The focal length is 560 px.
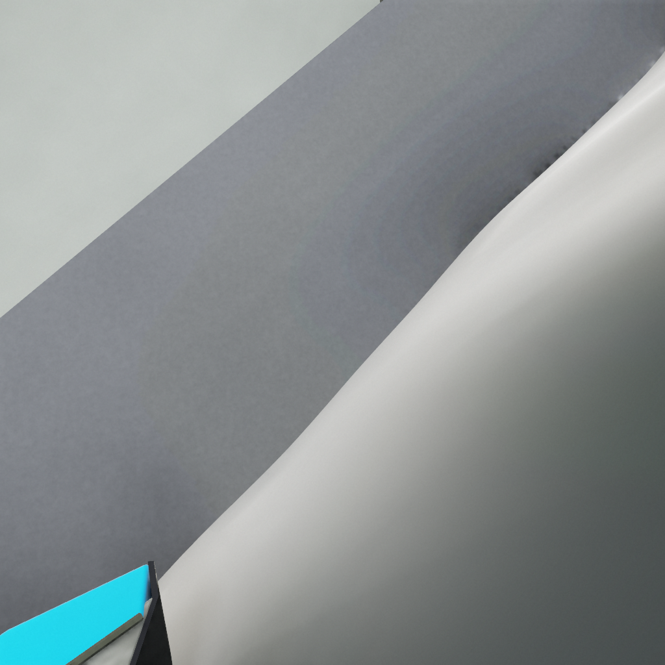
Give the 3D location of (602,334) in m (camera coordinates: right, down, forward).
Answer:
(0.036, 0.000, 0.075)

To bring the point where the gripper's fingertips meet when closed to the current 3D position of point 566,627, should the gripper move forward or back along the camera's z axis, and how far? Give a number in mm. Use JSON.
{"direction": "back", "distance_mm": 34}

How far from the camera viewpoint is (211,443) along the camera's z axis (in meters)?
0.228

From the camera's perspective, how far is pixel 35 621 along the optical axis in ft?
0.213

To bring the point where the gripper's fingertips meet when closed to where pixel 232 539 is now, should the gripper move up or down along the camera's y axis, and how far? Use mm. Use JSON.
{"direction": "down", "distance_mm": 21}

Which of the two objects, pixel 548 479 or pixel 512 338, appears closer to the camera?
pixel 548 479

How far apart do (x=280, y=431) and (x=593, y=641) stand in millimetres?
195

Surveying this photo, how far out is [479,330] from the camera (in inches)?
4.85

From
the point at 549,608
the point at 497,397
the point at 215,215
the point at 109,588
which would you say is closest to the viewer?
the point at 549,608

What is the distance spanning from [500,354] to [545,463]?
0.036 metres

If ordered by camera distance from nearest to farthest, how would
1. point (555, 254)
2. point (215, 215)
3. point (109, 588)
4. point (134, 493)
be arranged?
point (109, 588), point (555, 254), point (134, 493), point (215, 215)

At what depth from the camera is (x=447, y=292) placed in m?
0.204

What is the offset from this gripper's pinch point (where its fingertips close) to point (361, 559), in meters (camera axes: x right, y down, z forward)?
(0.002, -0.004, 0.007)

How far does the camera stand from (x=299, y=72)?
10.18 inches

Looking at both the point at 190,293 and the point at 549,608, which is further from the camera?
the point at 190,293

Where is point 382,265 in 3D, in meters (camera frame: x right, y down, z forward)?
(0.022, -0.030, 0.252)

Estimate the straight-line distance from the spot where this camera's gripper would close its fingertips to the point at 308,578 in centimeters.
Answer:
1.6

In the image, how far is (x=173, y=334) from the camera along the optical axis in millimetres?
231

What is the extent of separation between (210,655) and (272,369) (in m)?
0.148

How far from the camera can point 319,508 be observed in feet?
0.416

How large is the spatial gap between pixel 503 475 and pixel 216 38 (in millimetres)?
1136

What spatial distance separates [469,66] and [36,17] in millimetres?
1005

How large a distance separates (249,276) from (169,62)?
936mm

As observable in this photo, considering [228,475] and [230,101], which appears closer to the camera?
[228,475]

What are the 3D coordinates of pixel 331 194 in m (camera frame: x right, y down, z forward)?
(0.000, -0.062, 0.253)

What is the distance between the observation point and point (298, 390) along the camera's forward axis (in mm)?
237

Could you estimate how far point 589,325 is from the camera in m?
0.079
